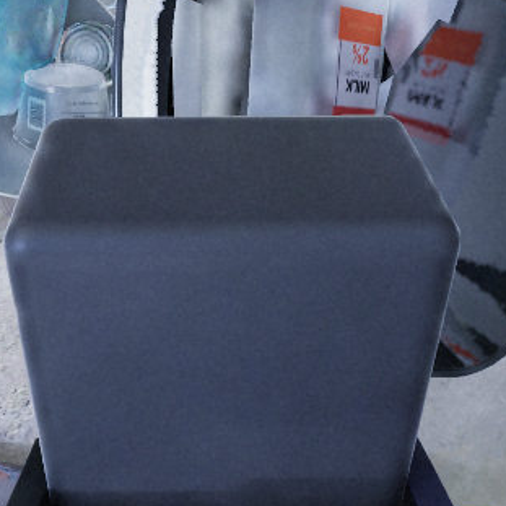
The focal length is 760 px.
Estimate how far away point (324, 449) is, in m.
0.147
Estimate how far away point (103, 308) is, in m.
0.125
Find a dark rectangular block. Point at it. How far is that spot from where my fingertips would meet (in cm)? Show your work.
Where the fingertips would meet: pixel (225, 455), depth: about 18.9 cm
Dark rectangular block: pixel (222, 288), depth: about 12.4 cm
Ahead = object depth - fingertip depth = 12.4 - 18.9 = -6.5 cm
Right of the fingertips: about -0.2 cm
Down from the fingertips: about -4.5 cm
Distance = sqrt(ahead^2 + right^2 + down^2) = sqrt((-6.5)^2 + (-0.2)^2 + (-4.5)^2) = 7.9 cm
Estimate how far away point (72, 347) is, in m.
0.130
